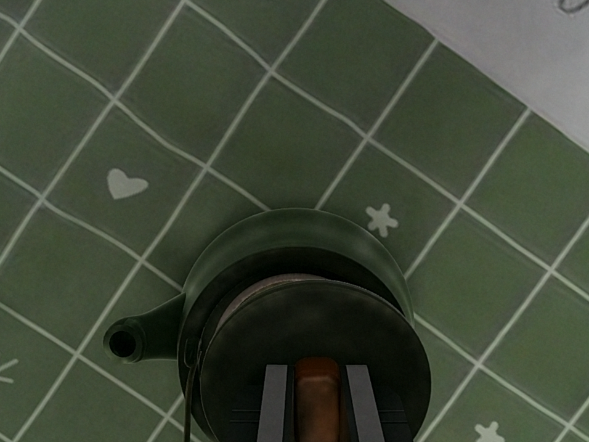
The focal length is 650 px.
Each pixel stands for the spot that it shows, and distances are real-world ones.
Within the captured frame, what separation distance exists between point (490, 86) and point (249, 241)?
0.12 meters

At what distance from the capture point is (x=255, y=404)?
14.8 cm

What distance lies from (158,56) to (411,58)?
10.3 cm

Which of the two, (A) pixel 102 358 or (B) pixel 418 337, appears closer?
(B) pixel 418 337

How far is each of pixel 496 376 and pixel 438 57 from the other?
0.445 feet

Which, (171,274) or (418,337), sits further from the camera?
(171,274)

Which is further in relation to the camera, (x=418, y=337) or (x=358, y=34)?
(x=358, y=34)

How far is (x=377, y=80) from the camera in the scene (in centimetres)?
26.4

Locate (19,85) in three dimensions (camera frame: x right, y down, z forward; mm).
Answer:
(-112, -55, 265)

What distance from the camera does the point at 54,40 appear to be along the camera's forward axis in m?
0.26

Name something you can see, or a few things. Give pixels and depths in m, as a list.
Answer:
- dark green pot [189,314]: 0.212 m

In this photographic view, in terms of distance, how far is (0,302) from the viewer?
273 mm

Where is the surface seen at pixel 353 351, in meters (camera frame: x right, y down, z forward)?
(0.014, 0.032, 0.160)

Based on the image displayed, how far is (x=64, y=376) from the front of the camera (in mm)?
276

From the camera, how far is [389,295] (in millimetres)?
210

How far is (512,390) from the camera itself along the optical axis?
0.902ft

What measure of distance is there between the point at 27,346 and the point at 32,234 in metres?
0.05

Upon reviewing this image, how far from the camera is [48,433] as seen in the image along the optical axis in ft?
0.91
